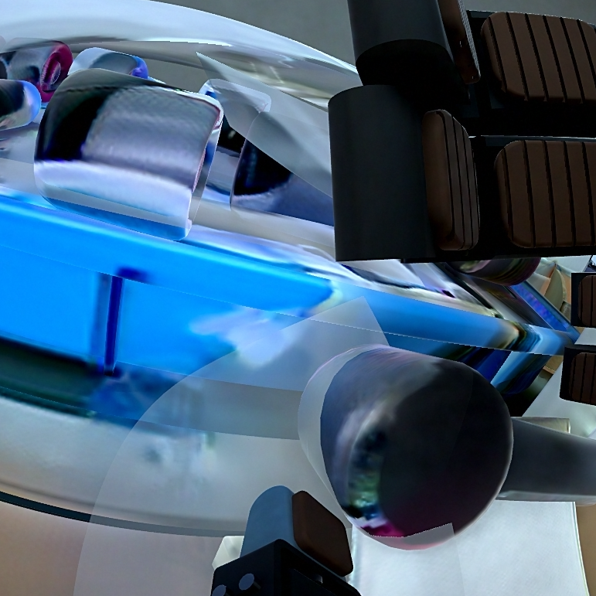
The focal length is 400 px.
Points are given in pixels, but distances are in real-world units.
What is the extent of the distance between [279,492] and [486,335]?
131 millimetres

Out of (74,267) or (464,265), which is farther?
(464,265)

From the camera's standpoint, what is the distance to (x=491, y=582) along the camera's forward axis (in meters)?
0.098

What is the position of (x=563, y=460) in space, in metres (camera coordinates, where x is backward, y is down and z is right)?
(-0.124, 0.067, 0.102)

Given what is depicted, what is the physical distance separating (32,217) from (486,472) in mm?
160

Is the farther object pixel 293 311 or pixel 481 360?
pixel 481 360

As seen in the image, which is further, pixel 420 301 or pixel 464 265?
pixel 464 265

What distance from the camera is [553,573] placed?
4.11 inches

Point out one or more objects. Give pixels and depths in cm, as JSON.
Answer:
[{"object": "handheld appliance", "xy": [415, 442], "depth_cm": 9.2}]

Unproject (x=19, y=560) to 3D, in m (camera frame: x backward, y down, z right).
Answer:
(-0.077, 0.076, -0.079)

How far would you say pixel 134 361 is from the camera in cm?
16.9

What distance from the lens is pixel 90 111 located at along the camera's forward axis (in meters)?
0.110

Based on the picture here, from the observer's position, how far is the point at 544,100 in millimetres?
51

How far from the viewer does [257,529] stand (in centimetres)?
8.3

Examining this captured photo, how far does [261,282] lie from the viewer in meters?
0.136

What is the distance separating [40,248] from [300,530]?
0.115 m

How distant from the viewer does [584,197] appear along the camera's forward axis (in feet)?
0.169

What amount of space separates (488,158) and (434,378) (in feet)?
0.181
